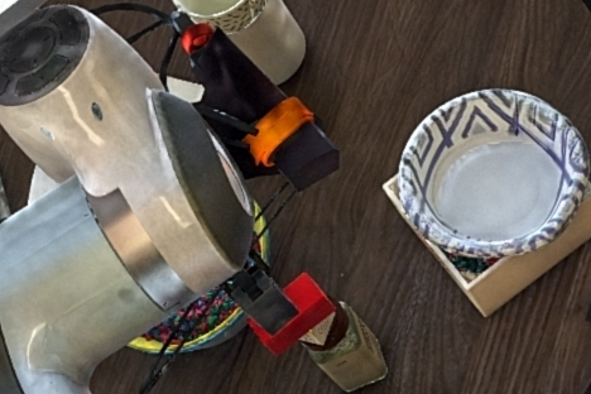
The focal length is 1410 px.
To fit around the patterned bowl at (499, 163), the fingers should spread 152 millimetres.
